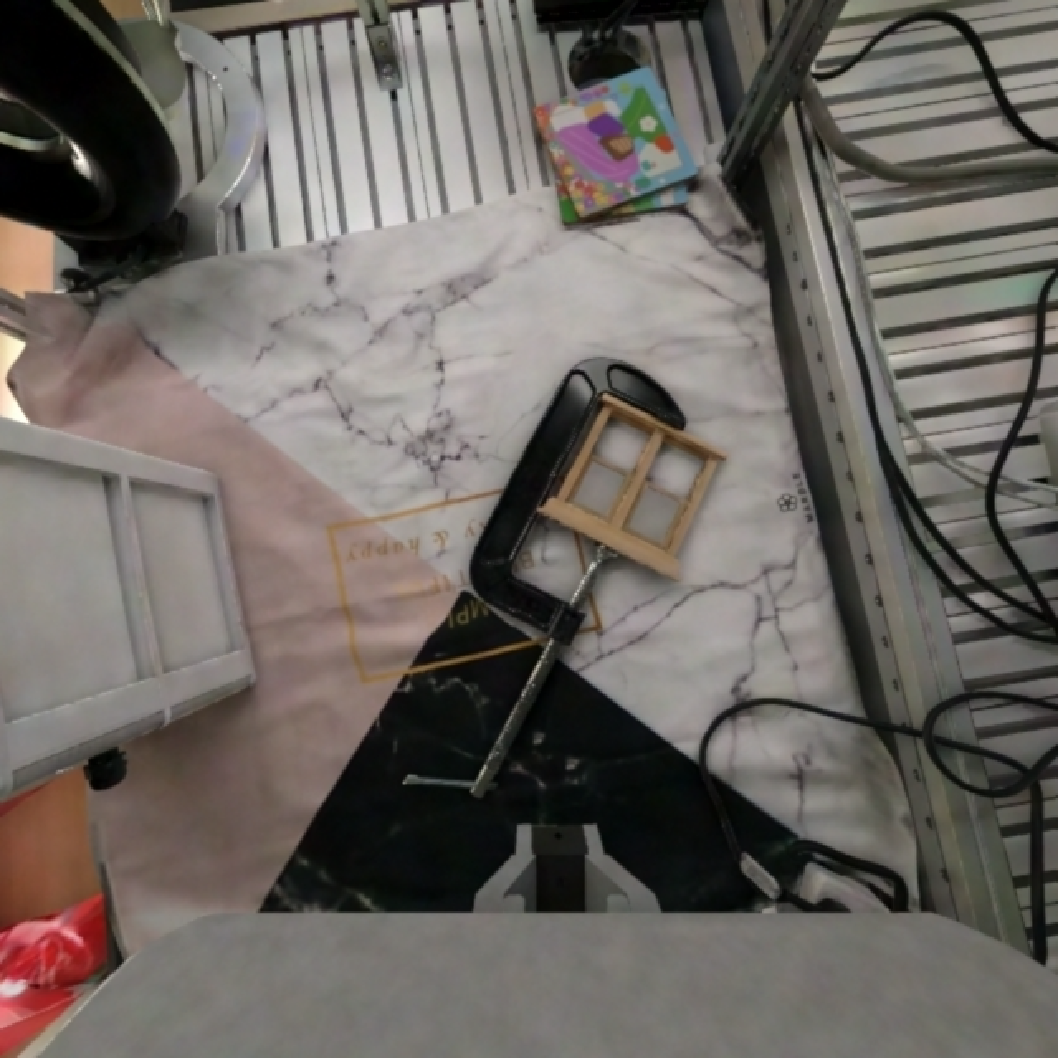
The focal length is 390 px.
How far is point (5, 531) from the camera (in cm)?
25.1
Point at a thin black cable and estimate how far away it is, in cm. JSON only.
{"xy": [1047, 614], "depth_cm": 32.3}
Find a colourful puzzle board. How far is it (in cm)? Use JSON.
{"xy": [627, 159], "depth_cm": 43.8}
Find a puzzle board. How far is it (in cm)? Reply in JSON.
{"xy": [676, 200], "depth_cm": 44.1}
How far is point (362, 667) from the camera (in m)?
0.41
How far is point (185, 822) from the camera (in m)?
0.40
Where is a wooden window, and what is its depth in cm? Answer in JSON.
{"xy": [642, 526], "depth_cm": 40.8}
